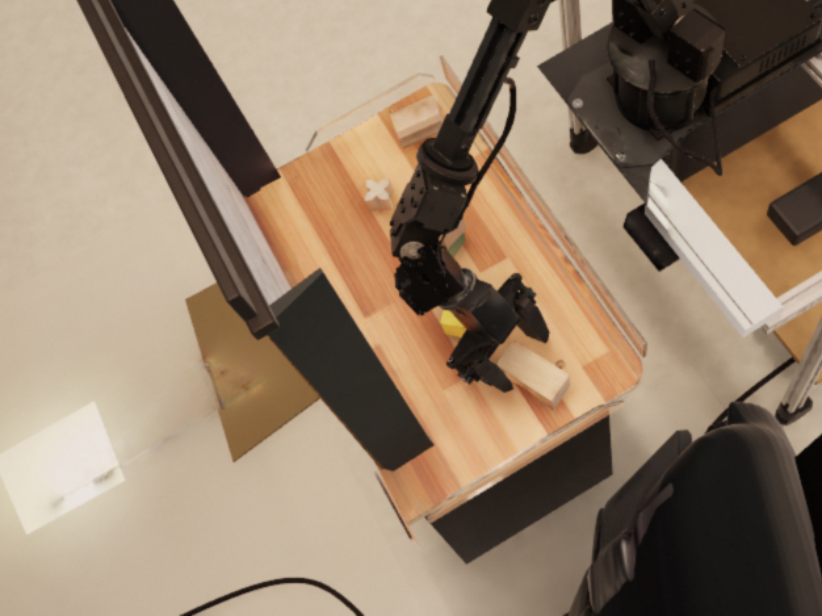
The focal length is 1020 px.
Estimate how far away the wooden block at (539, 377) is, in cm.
90.8
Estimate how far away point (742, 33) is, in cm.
95.9
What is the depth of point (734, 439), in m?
0.78
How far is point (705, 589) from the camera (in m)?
0.75
